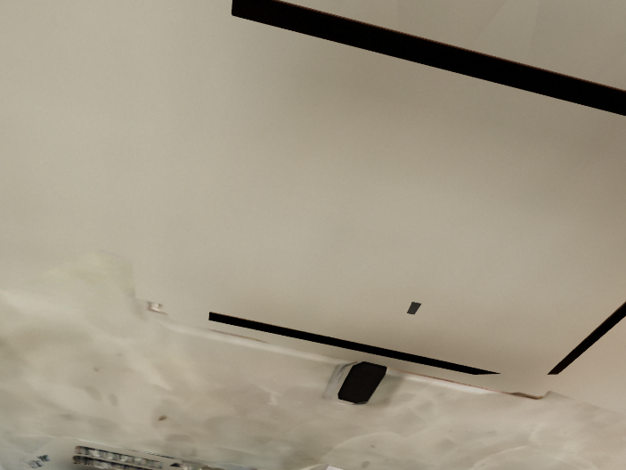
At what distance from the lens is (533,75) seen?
0.949 feet

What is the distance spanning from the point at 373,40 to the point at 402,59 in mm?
25

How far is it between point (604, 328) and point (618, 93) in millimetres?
277

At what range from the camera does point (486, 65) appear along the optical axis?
288 mm

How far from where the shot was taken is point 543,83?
0.29m

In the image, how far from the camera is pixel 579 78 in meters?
0.29

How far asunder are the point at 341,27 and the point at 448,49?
0.248ft

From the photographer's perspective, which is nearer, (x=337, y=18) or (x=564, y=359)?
(x=337, y=18)

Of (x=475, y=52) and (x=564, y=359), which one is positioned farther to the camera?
(x=564, y=359)

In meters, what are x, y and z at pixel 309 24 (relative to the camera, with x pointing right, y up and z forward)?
(-0.002, 0.145, 0.281)

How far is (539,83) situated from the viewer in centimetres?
29.2

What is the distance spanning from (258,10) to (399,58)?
103 mm

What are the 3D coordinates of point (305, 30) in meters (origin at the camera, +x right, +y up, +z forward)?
(-0.005, 0.142, 0.283)

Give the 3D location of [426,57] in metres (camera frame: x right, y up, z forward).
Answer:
(0.080, 0.125, 0.288)

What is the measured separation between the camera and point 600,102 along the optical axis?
29.7cm

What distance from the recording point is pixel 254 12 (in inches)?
10.99

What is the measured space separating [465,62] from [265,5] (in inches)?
5.66

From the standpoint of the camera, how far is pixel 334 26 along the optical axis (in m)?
0.28

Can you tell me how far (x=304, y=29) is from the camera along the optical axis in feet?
0.93

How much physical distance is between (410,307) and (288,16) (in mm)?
318
